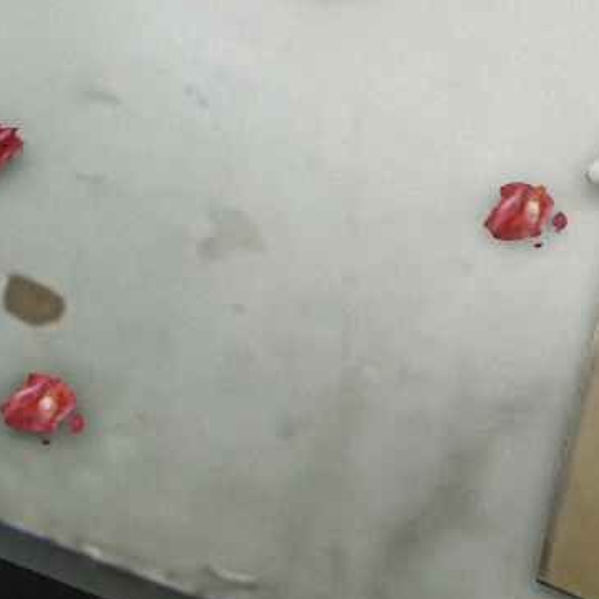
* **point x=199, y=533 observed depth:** 1058 millimeters.
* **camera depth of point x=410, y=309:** 1094 millimeters.
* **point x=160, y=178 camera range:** 1110 millimeters.
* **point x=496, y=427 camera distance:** 1077 millimeters.
